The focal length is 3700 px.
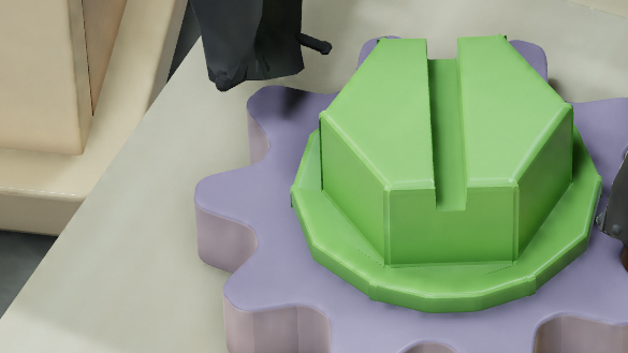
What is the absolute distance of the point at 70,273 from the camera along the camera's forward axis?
1.348 ft

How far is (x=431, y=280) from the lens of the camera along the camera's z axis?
1.290 ft

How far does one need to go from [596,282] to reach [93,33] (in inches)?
8.21

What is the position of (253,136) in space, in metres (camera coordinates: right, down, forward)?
(-0.007, -0.004, 0.417)

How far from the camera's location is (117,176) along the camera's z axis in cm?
42.1

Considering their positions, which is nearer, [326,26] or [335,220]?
[335,220]

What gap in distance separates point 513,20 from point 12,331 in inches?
2.93

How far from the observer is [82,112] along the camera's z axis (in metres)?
0.59

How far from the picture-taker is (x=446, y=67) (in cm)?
40.4

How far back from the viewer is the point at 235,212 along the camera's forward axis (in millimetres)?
404

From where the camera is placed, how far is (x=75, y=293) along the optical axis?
0.41 m

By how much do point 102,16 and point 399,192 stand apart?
0.706 ft

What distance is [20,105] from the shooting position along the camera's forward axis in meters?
0.58

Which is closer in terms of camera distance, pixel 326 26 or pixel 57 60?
pixel 326 26

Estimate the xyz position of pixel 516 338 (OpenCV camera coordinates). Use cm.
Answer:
(2.1, 1.7, 39.0)
